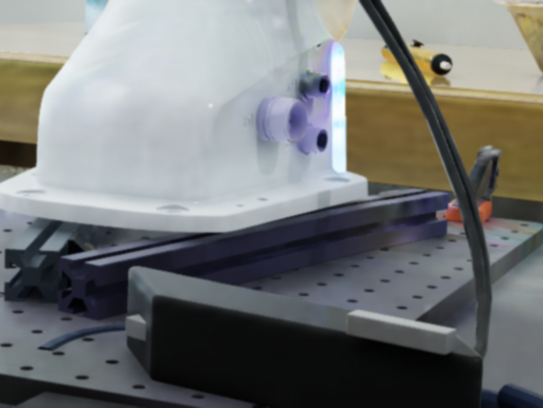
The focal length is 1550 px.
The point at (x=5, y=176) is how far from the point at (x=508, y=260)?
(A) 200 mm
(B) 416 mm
B
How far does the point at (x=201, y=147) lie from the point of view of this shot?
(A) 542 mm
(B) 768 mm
B
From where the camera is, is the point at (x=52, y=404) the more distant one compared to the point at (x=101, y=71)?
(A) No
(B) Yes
A
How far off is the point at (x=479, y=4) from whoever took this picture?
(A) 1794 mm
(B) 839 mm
A
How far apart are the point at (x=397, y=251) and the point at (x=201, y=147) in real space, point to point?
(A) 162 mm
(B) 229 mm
A
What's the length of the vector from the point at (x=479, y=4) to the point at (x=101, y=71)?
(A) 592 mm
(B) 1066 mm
B
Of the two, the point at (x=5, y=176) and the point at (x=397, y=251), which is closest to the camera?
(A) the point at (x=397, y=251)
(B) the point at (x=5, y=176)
A
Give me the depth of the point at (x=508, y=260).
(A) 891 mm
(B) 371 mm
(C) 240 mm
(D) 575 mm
A
